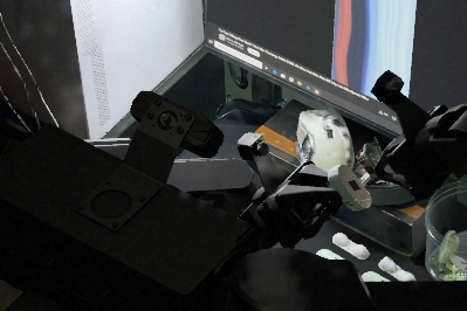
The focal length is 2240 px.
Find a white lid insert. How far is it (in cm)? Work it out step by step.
Location: (343, 243)
Edges: (334, 236), (368, 256)
Size in the image = √((368 − 334)² + (256 − 236)²) = 39 px
True size ≈ 5.3 cm
Depth = focal length × true size ÷ size in the image = 2240 × 5.3 ÷ 39 = 304.4 cm
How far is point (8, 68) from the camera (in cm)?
292.9
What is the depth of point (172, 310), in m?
2.11
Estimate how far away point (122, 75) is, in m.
2.92
